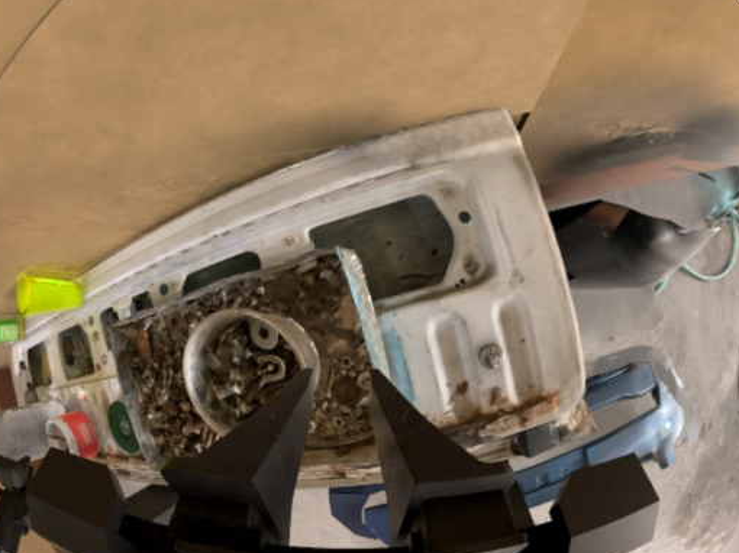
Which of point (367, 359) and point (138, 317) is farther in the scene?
point (138, 317)

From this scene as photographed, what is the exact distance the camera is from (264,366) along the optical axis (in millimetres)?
339

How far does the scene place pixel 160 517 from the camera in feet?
1.376

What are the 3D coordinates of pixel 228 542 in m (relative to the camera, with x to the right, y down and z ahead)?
(-0.037, 0.072, 0.065)

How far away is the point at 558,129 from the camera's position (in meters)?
0.479

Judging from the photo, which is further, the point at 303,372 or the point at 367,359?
the point at 367,359

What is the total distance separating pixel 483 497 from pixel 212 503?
7.4 centimetres

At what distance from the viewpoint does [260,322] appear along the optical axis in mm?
341

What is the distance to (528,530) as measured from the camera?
0.244 feet

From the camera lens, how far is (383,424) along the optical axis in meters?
0.106

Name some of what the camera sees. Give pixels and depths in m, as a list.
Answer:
- round container (197, 390): 0.307 m
- tray (149, 446): 0.403 m

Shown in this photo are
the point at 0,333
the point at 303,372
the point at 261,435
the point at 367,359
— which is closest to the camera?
the point at 261,435

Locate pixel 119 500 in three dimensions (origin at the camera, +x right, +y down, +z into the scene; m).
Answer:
(-0.062, 0.055, 0.054)

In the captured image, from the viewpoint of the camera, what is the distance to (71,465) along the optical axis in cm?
5.6

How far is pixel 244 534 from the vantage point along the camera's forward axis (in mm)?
69

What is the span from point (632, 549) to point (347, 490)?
1.106 meters

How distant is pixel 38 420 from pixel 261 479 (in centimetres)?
75.7

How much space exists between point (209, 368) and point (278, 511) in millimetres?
290
